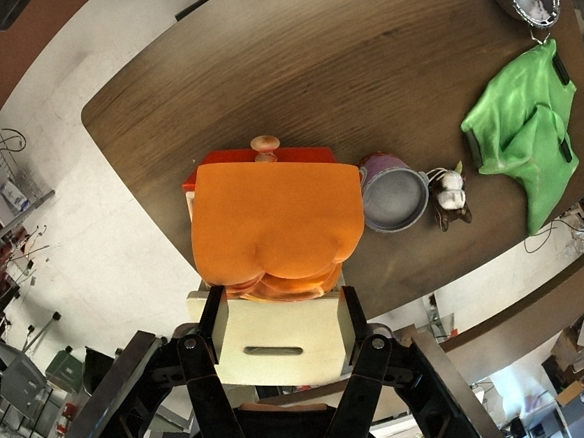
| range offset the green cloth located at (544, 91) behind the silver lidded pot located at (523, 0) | 6.4 cm |
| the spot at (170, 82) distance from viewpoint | 23.9 cm |
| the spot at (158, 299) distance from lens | 137.7 cm |
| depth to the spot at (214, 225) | 14.5 cm |
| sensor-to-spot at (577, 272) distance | 21.0 cm |
